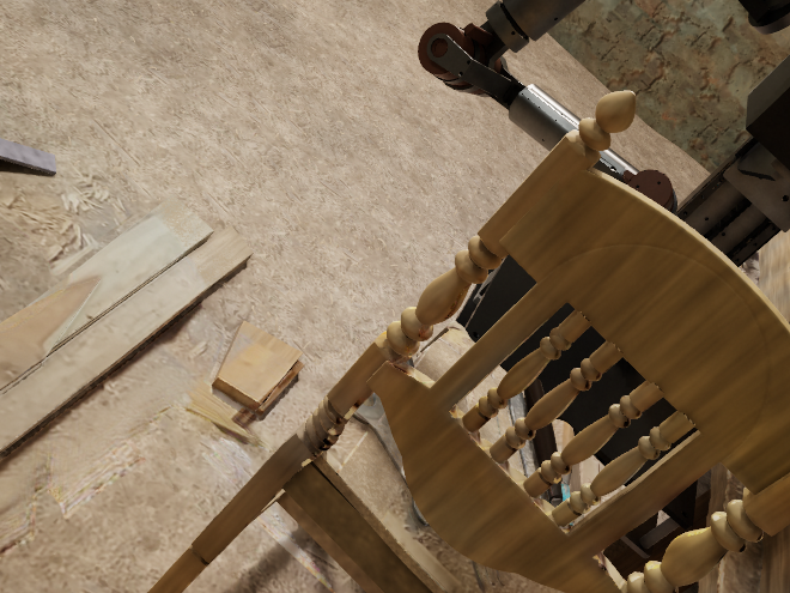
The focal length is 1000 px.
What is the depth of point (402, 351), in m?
1.019
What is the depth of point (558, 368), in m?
1.587
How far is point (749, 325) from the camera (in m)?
0.872
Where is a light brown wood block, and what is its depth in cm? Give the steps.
Location: (256, 350)
Endpoints: (226, 353), (278, 382)
Size in the image = sqrt((278 - 226)^2 + (382 - 353)^2) = 60 px
Physical size ≈ 10.1 cm
Depth = focal length * physical size / size in the image = 1000 * 10.1 / 60 = 168.3 cm
